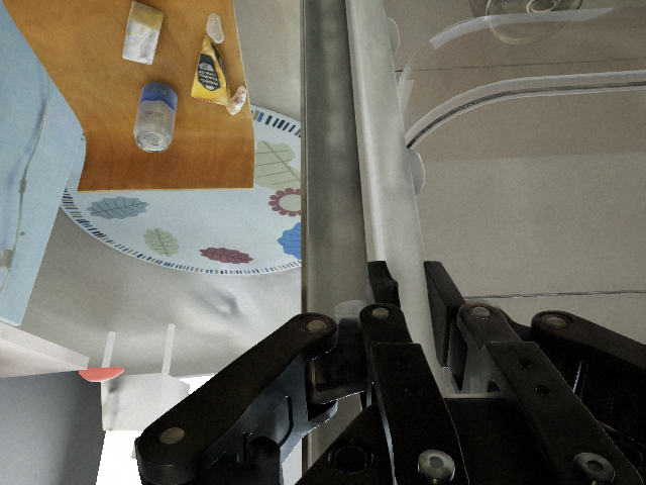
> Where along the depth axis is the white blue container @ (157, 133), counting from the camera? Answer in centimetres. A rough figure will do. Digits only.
80
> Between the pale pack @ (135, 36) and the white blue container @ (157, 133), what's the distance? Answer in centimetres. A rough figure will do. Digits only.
16
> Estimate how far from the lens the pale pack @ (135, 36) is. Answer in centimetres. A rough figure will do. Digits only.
71
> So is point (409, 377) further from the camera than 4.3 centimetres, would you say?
yes
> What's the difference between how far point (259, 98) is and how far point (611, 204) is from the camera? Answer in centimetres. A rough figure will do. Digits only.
137
